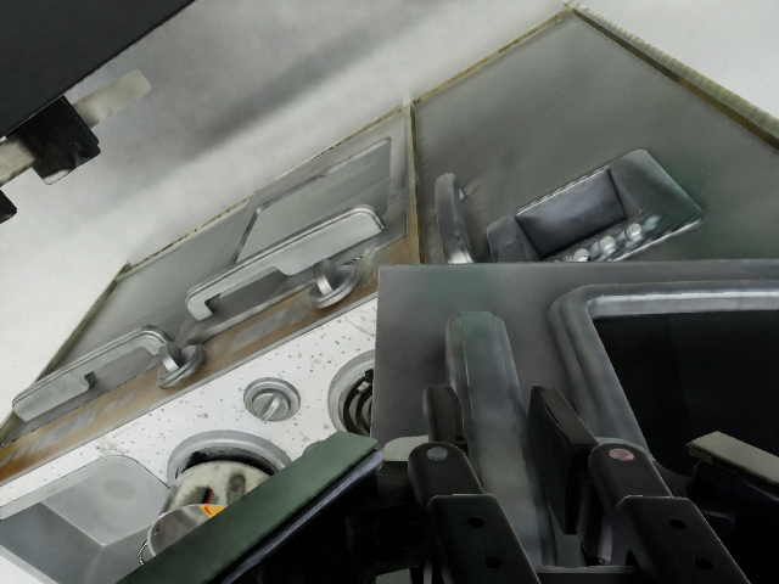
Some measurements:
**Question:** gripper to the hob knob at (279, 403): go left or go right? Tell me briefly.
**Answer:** Going by the photo, left.

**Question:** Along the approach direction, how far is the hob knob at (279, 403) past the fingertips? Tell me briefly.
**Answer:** Estimated 36.8 cm.

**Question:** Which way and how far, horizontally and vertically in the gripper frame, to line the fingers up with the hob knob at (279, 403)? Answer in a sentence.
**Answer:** Move 12.5 cm left and 16.0 cm down.

